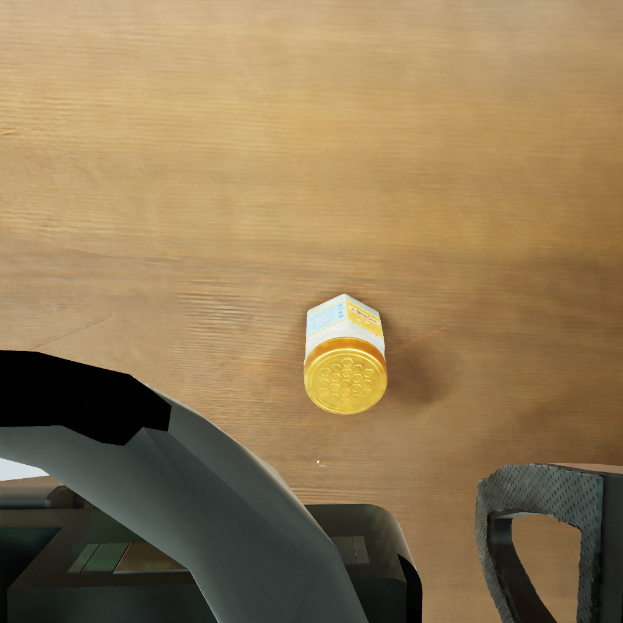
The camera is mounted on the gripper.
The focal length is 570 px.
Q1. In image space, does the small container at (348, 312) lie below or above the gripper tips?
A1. above

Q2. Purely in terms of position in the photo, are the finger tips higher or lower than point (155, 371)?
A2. lower

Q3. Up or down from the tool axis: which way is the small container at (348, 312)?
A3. up

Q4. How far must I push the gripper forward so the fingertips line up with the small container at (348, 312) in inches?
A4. 5.1 in

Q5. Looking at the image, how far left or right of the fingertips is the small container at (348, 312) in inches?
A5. right by 0.5 in

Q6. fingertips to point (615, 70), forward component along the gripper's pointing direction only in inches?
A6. 4.2 in

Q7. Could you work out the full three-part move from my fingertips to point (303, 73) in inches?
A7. left by 0.3 in, then up by 5.7 in, then forward by 4.2 in

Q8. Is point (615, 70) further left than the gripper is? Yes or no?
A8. no

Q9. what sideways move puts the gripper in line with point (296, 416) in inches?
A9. left by 0.5 in

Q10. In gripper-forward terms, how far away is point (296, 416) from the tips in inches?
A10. 7.1 in

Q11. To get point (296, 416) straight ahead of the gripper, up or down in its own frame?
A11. down

